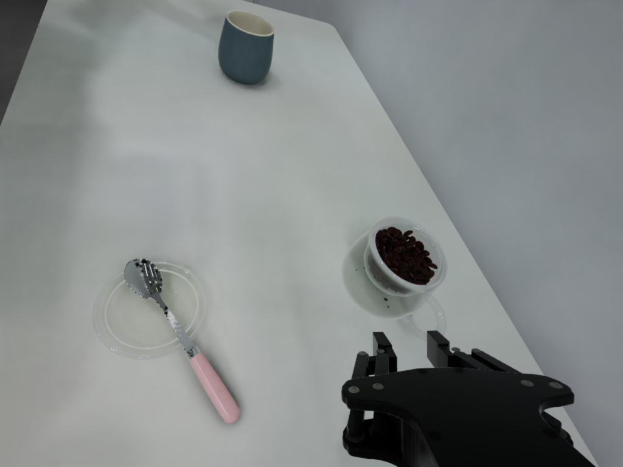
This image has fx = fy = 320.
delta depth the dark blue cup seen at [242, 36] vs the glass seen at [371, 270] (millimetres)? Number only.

170

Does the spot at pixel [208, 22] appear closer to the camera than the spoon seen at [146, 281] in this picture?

No.

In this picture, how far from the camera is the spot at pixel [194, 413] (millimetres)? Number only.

265

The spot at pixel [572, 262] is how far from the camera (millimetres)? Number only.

391

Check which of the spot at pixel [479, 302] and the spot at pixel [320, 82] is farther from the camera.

spot at pixel [320, 82]

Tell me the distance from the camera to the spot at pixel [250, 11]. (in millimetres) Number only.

757

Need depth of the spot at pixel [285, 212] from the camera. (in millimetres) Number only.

424

